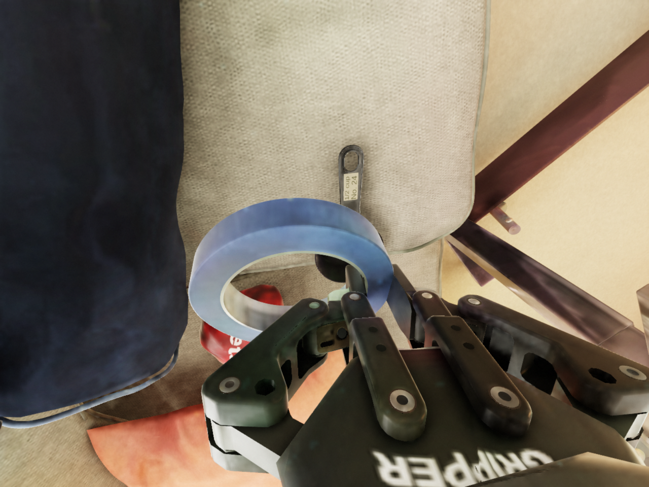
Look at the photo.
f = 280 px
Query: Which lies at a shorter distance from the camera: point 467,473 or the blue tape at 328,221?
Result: point 467,473
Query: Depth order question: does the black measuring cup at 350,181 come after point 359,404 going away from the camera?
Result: yes
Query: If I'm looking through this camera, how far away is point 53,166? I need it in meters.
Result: 0.155 m
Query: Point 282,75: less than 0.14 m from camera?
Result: no
